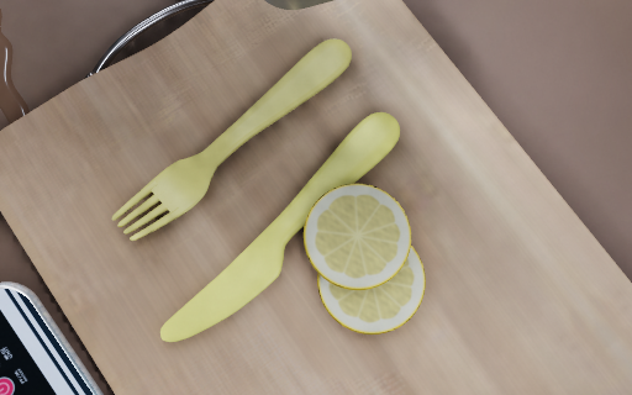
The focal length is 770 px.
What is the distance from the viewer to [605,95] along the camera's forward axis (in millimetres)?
460

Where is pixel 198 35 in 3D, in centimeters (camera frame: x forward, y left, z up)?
(44.8, 6.8, 9.4)

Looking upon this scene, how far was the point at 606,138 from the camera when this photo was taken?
1.486 feet

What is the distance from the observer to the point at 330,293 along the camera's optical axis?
16.02 inches

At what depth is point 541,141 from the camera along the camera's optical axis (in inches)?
17.81

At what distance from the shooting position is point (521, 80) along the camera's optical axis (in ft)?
1.515

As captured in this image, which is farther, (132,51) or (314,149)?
(132,51)

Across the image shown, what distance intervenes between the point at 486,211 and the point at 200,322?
166 mm

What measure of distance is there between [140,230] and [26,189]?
6.8 centimetres

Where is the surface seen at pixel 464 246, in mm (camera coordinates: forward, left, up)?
(418, -81, -26)

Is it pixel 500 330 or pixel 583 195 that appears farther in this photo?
pixel 583 195

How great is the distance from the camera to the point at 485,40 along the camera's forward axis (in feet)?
1.537

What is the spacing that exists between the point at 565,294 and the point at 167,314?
212 mm

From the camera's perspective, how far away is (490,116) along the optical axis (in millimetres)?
437

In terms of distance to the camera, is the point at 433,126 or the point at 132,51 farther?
the point at 132,51

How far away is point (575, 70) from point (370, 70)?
0.414 feet

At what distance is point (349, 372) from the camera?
15.77 inches

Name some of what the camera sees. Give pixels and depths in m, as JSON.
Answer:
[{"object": "yellow lemon slice", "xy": [336, 240], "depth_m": 0.409}, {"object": "yellow knife", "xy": [351, 168], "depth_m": 0.422}, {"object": "yellow fork", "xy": [327, 61], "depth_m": 0.438}]
